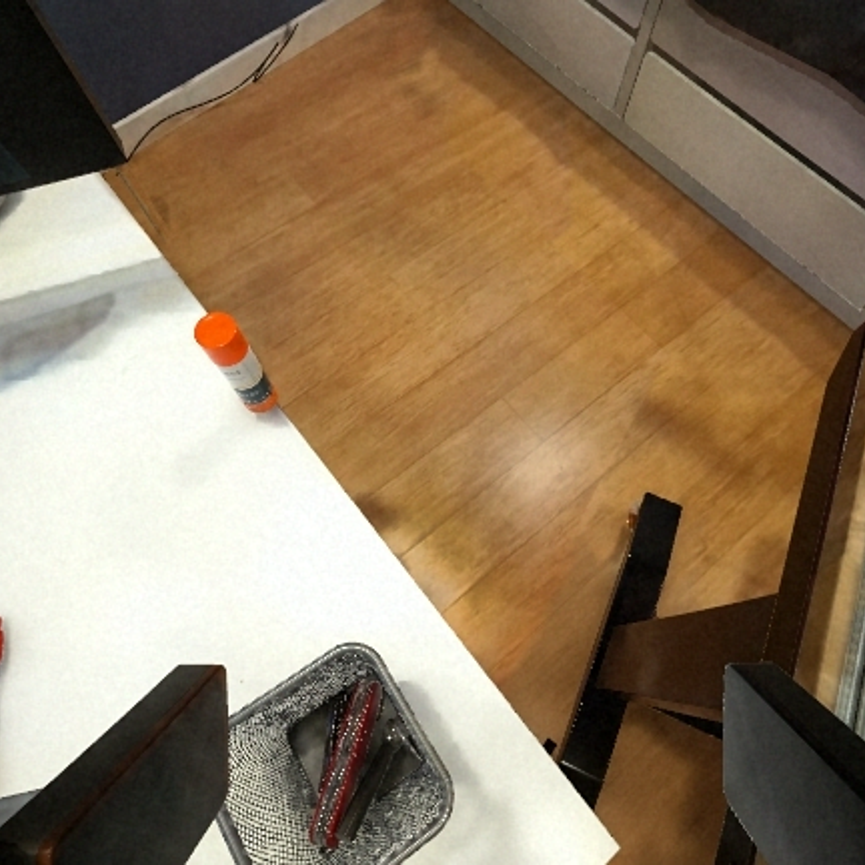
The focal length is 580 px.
Question: Are my fingertips within 20 cm of the black key fob seen at 385,757?
A) No
B) Yes
Answer: A) No

Question: quick check: the glue stick seen at 241,381 left or right of the tool tip
A) right
B) left
Answer: B) left

Question: The mesh basket seen at 309,747, left or right of the fingertips, and how much?
A) right: 10.5 cm
B) left: 10.5 cm
Answer: B) left: 10.5 cm

Question: From the end effector's own viewpoint, up or down to point at the mesh basket seen at 309,747?
A) up
B) down
Answer: B) down

Question: What distance lies between the point at 385,569 and the tips of the gripper?
A) 20.9 cm
B) 33.5 cm
Answer: B) 33.5 cm

Question: Given the gripper's current pointing direction, how far ahead of the fingertips is the glue stick seen at 241,381?
A) 49.6 cm
B) 20.1 cm
C) 31.6 cm
D) 77.9 cm
Answer: C) 31.6 cm

